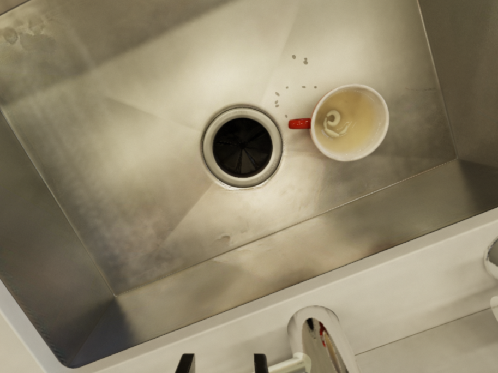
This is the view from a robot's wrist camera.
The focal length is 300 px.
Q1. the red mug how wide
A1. Around 0.09 metres

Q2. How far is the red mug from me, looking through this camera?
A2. Around 0.37 metres

